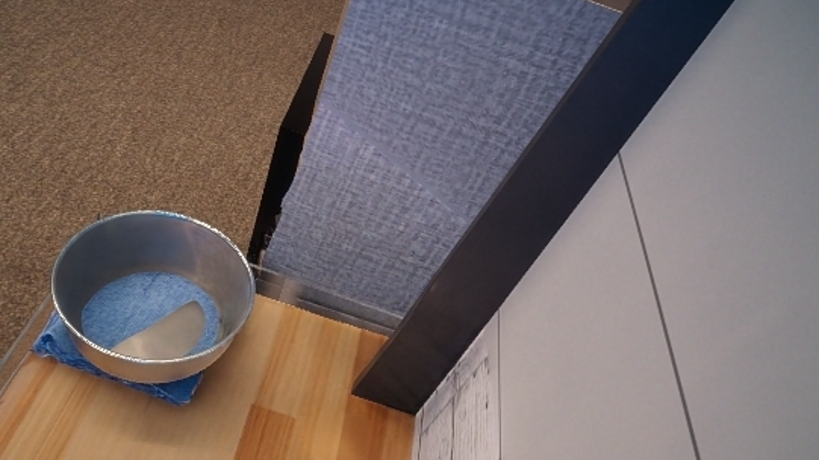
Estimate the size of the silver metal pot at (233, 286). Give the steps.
Actual span ≈ 11.6 cm
Opposite edges: (86, 226), (217, 357)
Span in pixels = sqrt((217 - 86)^2 + (357 - 226)^2) = 185 px
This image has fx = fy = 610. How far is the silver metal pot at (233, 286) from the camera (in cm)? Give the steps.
Distance from the camera = focal length * actual span / span in pixels = 610 * 11.6 / 185 = 38.2 cm
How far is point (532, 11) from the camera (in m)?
0.320
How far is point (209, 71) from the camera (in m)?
1.567
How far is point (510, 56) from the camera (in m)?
0.337
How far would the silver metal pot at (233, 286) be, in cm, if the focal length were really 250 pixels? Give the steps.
Distance from the camera = focal length * actual span / span in pixels = 250 * 11.6 / 185 = 15.7 cm
